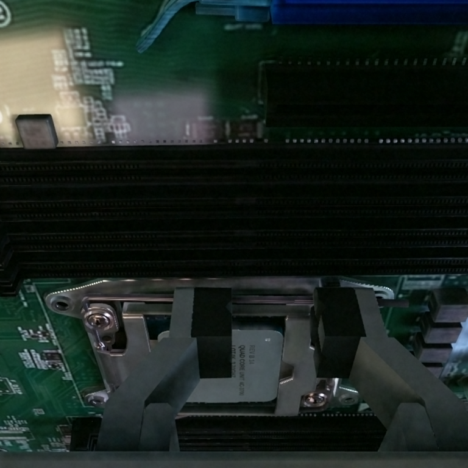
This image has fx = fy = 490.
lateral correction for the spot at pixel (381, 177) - right
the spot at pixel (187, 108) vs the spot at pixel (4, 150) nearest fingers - the spot at pixel (187, 108)
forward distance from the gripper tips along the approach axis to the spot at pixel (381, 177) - 0.6 centimetres
